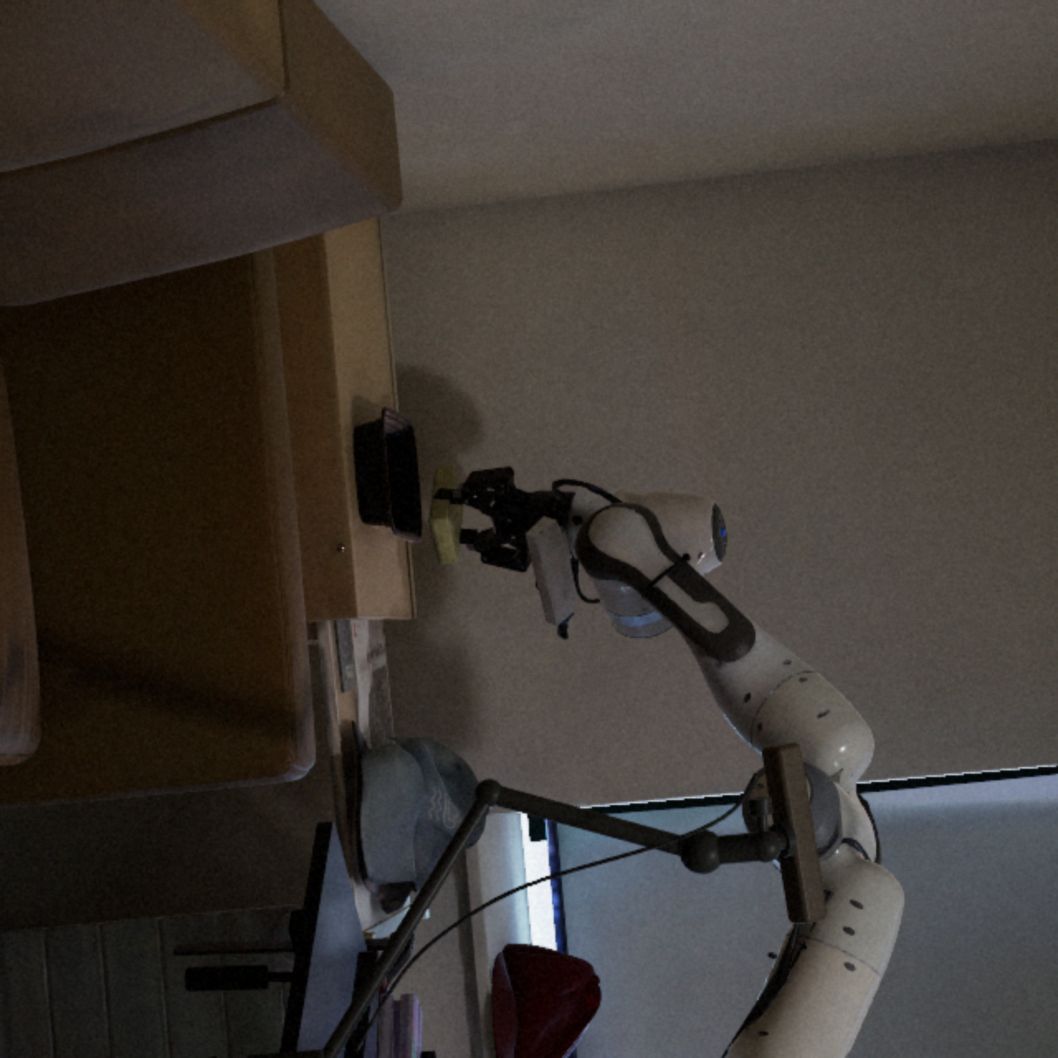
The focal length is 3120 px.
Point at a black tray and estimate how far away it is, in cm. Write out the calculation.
Location: (382, 442)
Edge pixels: (381, 411), (391, 532)
Span in pixels = √((391 - 381)² + (532 - 411)²) = 121 px
Physical span ≈ 14.2 cm
Distance from the camera = focal length · physical span / span in pixels = 3120 · 14.2 / 121 = 366.1 cm
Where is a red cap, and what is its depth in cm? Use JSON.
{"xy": [552, 997], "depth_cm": 400.2}
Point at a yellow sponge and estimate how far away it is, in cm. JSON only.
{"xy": [442, 521], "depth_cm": 369.3}
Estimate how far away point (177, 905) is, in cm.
402.6
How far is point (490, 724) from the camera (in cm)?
398.9
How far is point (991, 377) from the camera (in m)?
3.94
